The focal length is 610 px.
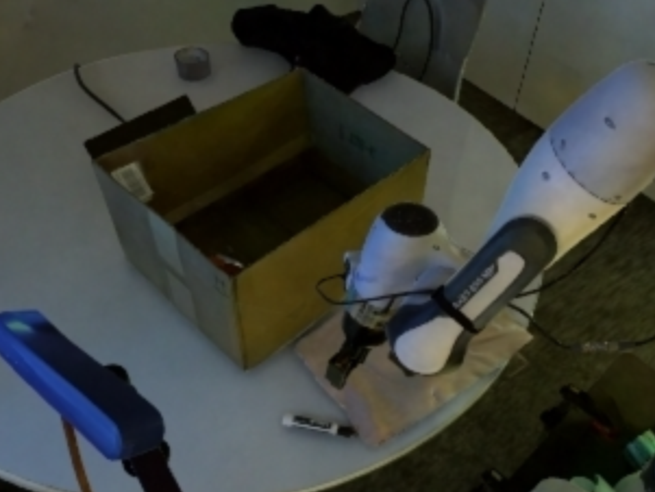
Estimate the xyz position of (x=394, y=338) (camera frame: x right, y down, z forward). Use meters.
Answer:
(0.080, 0.107, 0.693)

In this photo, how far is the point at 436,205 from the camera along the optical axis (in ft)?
4.633

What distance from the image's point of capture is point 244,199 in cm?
140.9

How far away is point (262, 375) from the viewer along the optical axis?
110.2cm

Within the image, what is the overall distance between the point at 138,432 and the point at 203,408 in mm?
684

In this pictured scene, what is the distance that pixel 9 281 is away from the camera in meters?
1.255

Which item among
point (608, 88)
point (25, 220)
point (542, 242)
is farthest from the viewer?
point (25, 220)

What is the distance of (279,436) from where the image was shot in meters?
1.020

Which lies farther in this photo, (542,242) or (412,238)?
(412,238)

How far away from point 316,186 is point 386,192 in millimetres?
362

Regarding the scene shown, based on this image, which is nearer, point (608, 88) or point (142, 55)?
point (608, 88)

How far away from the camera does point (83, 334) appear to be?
1169mm

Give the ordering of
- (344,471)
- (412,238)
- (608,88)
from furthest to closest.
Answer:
1. (344,471)
2. (412,238)
3. (608,88)

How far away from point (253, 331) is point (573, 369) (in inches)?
51.35

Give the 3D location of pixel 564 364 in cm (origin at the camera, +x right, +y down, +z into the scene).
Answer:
(79.5, 39.8, 192.5)

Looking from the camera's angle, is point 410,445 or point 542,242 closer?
point 542,242

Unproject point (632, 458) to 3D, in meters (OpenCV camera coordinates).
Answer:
(0.504, 0.352, 0.928)

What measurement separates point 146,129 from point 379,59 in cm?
65.4

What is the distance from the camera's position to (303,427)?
1.018m

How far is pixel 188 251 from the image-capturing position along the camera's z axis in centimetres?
98.1

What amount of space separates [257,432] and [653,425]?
0.690 metres

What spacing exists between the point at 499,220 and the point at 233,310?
1.657 ft

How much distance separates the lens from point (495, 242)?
1.933ft
